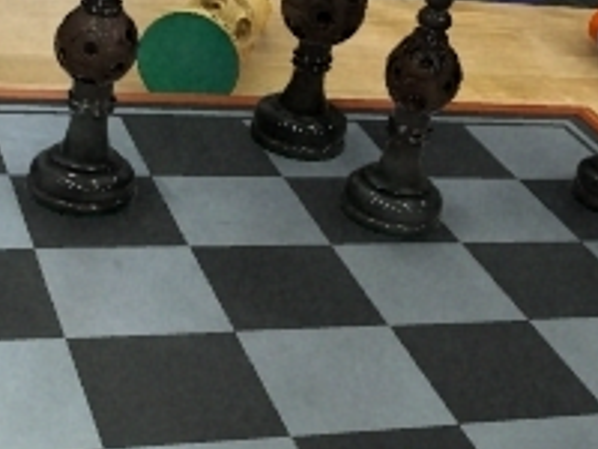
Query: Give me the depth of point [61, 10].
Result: about 53.6 cm
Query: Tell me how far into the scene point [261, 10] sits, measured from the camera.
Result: about 52.3 cm
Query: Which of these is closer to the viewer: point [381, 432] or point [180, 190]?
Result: point [381, 432]
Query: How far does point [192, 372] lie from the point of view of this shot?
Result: about 29.0 cm
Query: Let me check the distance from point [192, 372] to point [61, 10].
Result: about 28.2 cm
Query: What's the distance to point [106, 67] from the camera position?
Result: about 32.7 cm
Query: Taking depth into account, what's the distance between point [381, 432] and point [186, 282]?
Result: about 6.7 cm
